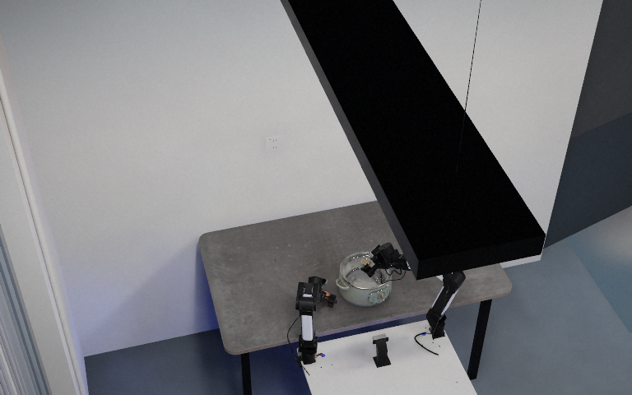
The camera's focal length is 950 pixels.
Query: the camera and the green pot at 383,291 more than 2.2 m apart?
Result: yes
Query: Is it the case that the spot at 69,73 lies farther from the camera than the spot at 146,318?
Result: no
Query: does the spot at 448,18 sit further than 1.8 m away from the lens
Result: yes
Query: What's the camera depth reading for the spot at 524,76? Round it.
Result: 4.6 m
